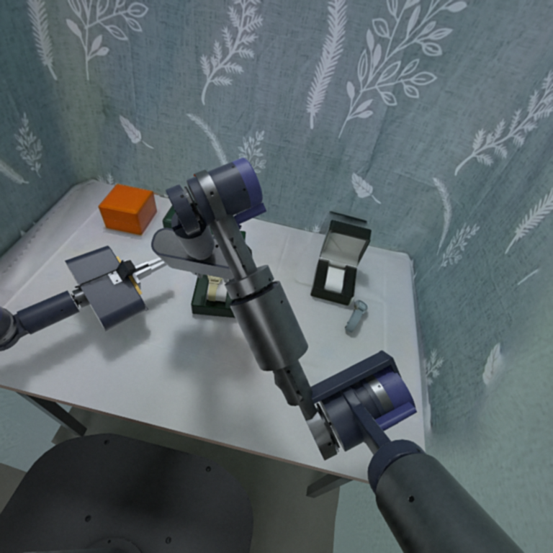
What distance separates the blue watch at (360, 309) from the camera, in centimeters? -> 78.7 cm.
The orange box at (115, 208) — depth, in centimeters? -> 82.3 cm.
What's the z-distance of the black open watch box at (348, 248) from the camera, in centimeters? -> 85.6 cm.
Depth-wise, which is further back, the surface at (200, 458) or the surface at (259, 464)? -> The surface at (259, 464).
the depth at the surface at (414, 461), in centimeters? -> 31.0 cm.
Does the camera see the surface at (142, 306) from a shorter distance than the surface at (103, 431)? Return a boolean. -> True
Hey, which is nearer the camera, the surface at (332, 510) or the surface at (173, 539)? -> The surface at (173, 539).
